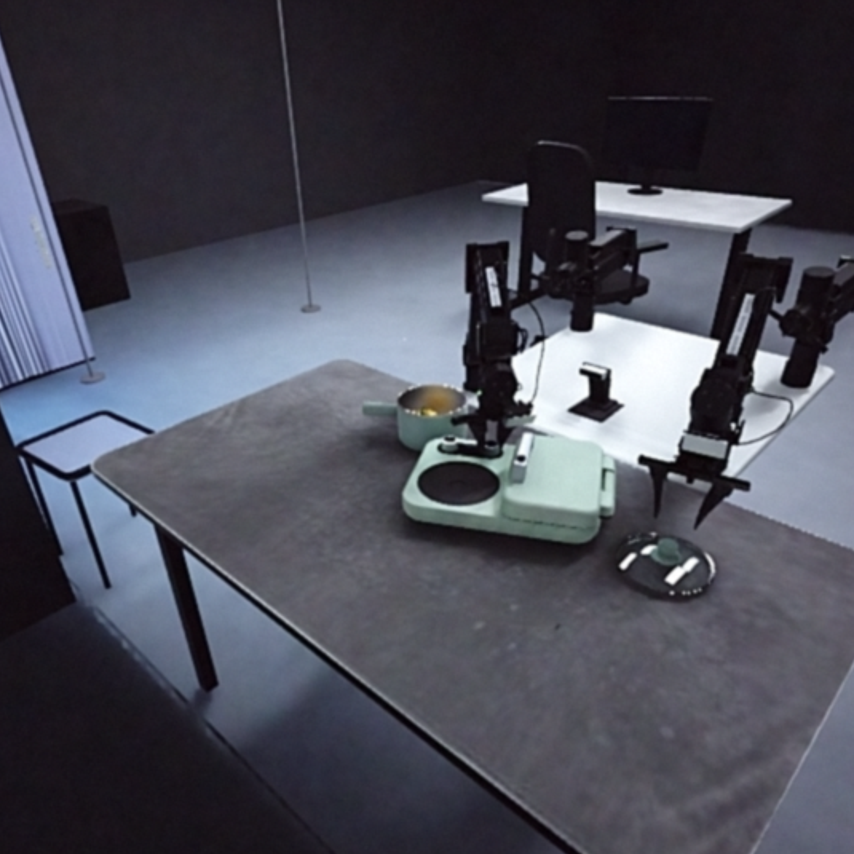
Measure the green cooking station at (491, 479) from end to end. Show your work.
Physical size ≈ 37.8 cm
Opposite edges: (413, 469), (614, 496)
Apparent size = sqrt((614 - 413)^2 + (496 - 469)^2) = 203 px
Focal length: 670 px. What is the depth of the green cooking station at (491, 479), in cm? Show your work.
Distance from the camera = focal length * physical size / apparent size = 670 * 37.8 / 203 = 124.8 cm
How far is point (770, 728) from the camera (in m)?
0.862
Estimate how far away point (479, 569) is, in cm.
114.4
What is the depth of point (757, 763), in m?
0.821
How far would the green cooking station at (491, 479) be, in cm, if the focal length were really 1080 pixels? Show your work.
Distance from the camera = focal length * physical size / apparent size = 1080 * 37.8 / 203 = 201.1 cm
